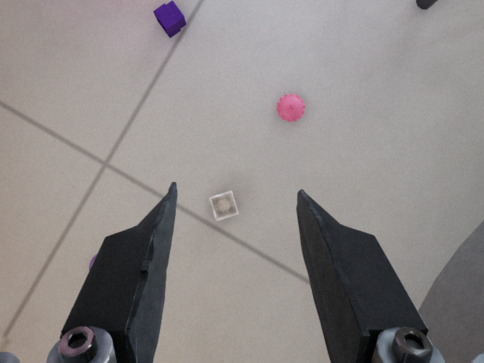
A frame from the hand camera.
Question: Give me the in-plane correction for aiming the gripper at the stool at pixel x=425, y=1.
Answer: 180 mm right, 53 mm up.

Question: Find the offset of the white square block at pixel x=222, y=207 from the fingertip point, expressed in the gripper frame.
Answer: 7 mm left, 115 mm down, 169 mm forward.

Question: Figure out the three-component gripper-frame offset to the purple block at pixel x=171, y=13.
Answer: 53 mm left, 44 mm up, 239 mm forward.

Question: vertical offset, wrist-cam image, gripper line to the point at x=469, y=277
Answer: 102 mm down.

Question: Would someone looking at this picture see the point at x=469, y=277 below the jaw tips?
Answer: Yes.

